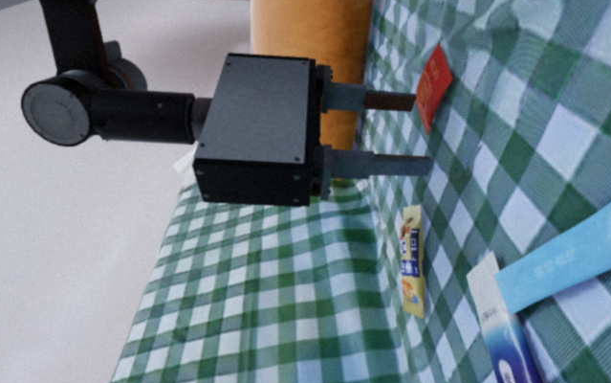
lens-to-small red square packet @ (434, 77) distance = 0.329 meters.
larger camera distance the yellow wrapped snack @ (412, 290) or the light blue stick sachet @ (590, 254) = The yellow wrapped snack.
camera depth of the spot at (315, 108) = 0.300 meters.
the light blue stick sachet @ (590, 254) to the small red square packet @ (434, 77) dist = 0.217 meters.
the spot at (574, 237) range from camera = 0.167 meters.
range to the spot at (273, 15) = 0.663 meters.
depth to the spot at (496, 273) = 0.223 meters.
